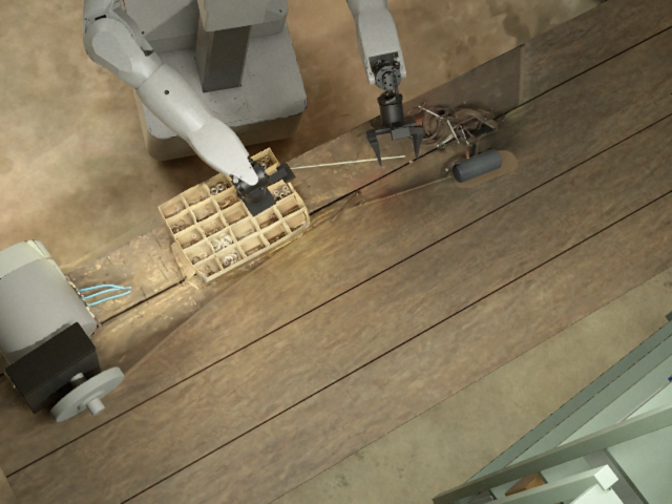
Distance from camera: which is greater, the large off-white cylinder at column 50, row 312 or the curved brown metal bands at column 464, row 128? the curved brown metal bands
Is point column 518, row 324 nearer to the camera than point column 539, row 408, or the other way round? point column 518, row 324
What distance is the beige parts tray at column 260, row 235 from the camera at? 2.97 metres
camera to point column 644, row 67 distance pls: 3.30 metres
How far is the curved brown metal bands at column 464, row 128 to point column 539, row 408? 1.11 metres
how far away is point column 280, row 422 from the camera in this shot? 2.87 metres
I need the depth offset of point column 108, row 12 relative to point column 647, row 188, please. -0.56 metres
